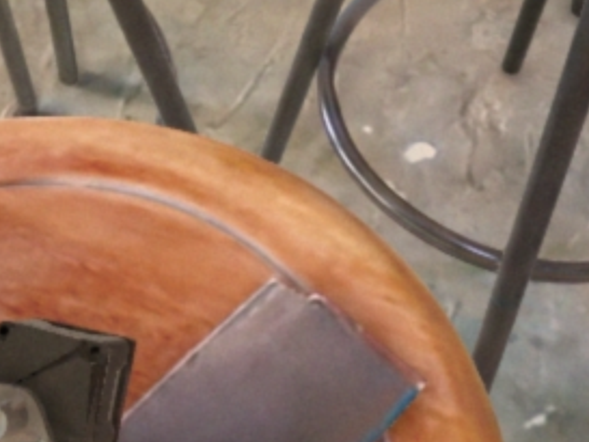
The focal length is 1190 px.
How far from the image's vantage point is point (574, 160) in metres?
1.403

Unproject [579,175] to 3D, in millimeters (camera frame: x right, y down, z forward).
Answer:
(328, -53, 1392)

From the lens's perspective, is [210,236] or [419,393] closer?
[419,393]

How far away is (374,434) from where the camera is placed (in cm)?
39.5

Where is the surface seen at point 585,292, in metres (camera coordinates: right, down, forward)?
(0.316, 0.077, 1.313)

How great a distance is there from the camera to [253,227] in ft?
1.454

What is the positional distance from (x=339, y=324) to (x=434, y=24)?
113.7cm

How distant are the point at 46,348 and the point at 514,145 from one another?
120.8 centimetres

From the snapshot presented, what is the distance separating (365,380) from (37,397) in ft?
0.572

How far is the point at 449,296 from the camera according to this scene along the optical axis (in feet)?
4.275

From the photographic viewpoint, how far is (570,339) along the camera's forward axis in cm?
128.3

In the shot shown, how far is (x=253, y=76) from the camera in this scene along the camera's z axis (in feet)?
4.749

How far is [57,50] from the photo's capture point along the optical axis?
4.545 ft

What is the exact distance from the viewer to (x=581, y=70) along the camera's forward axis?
0.778 metres

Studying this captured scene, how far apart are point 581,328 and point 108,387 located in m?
1.093

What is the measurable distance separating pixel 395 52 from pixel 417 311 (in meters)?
1.079

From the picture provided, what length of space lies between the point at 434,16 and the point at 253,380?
1.164 metres

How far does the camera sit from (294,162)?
54.52 inches

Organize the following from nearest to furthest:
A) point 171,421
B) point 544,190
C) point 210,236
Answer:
point 171,421 → point 210,236 → point 544,190

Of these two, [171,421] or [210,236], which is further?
[210,236]

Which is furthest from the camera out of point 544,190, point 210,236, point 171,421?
point 544,190

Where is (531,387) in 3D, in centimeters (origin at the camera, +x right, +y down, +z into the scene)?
(24.5, 17.2, 125.2)
